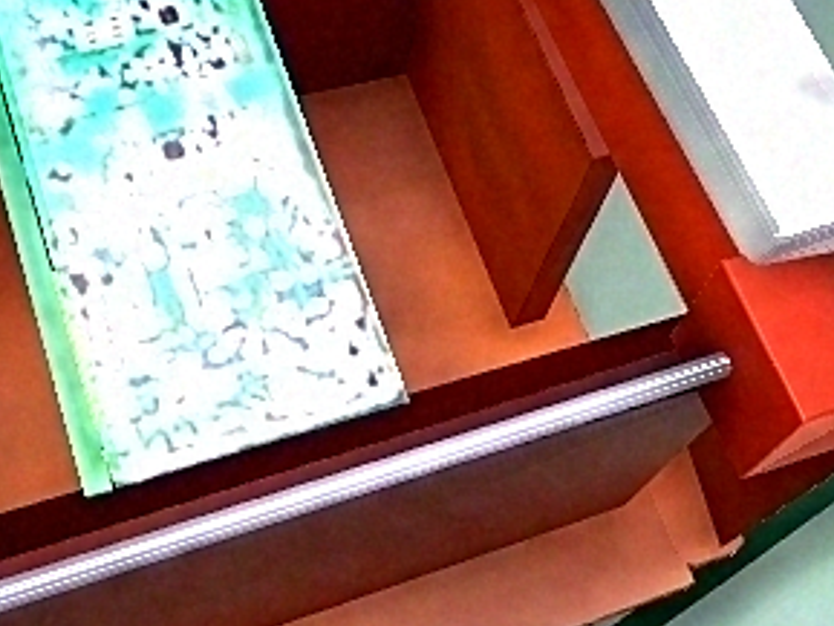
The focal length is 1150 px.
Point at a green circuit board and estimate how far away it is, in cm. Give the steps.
Position in the image: (165, 301)
Edges: (8, 211), (305, 126)
Size in pixels = √((305 − 8)² + (211 − 126)²) = 309 px
True size ≈ 7.4 cm
Depth = focal length × true size ÷ size in pixels = 1150 × 7.4 ÷ 309 = 27.5 cm
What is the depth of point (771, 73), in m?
0.240
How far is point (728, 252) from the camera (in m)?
0.240
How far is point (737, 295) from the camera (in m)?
0.231
